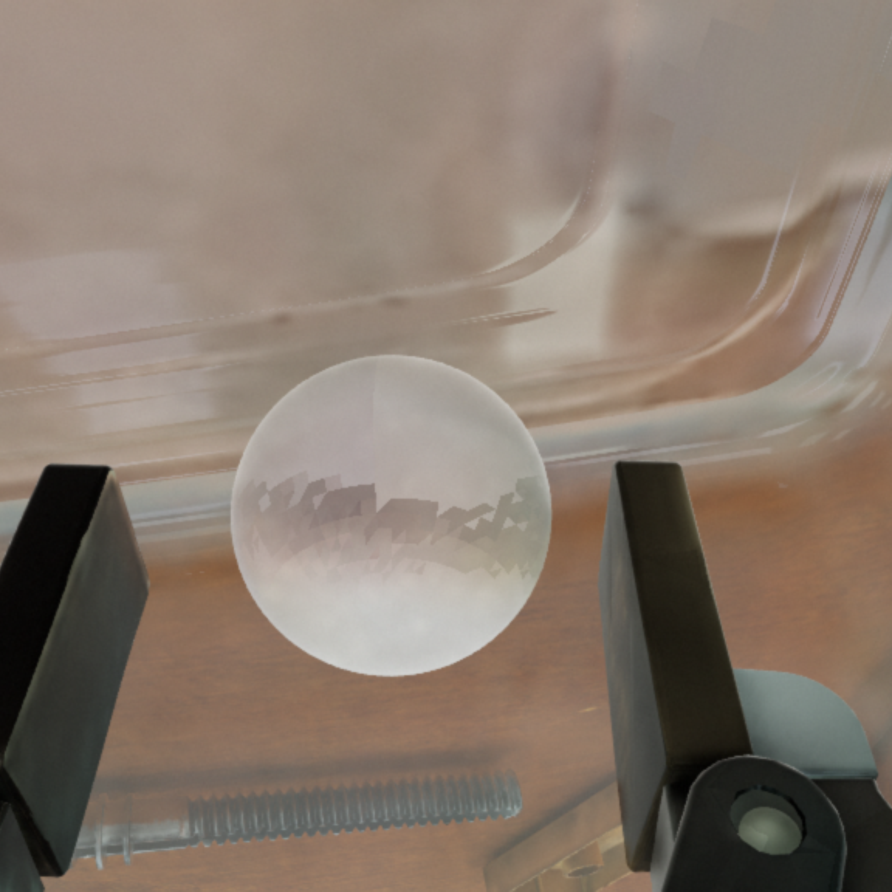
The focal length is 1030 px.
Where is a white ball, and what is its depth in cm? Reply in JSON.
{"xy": [434, 553], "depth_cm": 10.0}
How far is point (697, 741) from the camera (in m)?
0.085
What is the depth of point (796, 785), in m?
0.080
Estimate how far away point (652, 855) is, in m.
0.094
